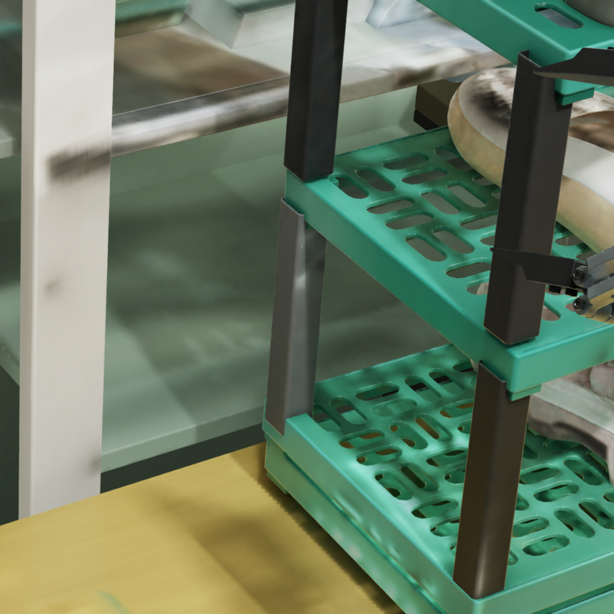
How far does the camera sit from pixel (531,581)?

About 4.6 feet.

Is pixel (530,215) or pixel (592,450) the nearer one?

Pixel (530,215) is closer.

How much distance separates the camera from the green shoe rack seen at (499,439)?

I'd say 4.4 feet.

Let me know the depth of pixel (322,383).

About 5.2 feet.

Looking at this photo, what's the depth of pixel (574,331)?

Roughly 4.3 feet.

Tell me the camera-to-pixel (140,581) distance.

Somewhere near 4.9 feet.

